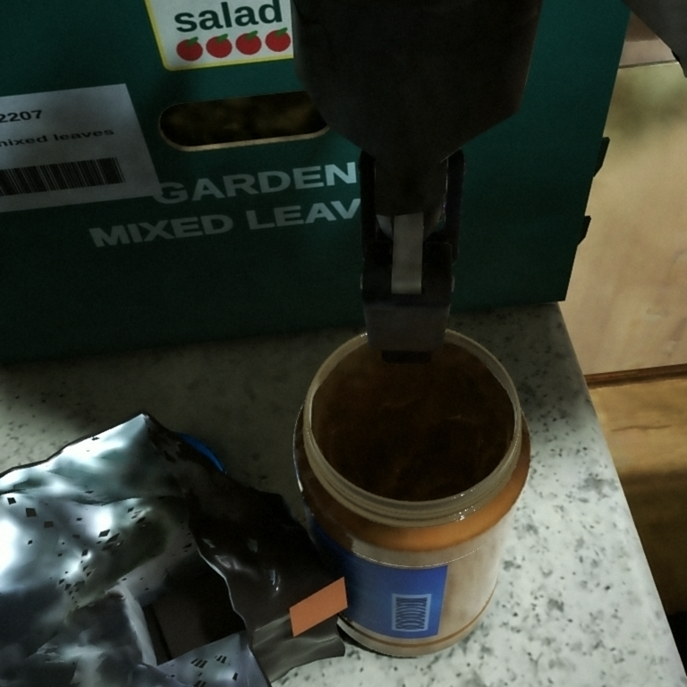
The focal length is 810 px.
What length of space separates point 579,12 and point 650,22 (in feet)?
0.744

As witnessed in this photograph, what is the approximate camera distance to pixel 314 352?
1.869ft

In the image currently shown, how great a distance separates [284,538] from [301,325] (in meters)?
0.231

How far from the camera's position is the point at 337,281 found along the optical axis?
0.541m

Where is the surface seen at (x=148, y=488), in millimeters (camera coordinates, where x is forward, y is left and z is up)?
(358, 86, -64)

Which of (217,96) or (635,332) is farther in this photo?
(635,332)

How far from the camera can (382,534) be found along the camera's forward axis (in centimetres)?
32.2

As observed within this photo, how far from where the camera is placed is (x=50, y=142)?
0.427m

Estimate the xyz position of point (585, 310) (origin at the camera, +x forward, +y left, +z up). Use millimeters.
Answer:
(1290, -386, 52)

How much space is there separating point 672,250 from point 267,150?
2.999 feet

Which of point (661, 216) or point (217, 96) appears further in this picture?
point (661, 216)

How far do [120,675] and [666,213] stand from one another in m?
1.021

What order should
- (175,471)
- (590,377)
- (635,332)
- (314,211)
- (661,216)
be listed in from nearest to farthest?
(175,471) → (314,211) → (661,216) → (635,332) → (590,377)

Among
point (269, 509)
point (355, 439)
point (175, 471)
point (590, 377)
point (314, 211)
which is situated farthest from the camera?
point (590, 377)

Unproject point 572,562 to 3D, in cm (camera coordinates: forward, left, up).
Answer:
(47.0, -13.3, -12.7)

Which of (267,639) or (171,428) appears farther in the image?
(171,428)

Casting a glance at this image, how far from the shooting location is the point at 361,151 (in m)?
0.272

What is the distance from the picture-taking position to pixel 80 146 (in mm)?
431

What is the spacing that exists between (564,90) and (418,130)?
0.240 metres

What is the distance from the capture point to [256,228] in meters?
0.494

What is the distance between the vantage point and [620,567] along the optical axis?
1.530ft

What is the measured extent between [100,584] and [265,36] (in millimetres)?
264

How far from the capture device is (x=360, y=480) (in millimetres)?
415
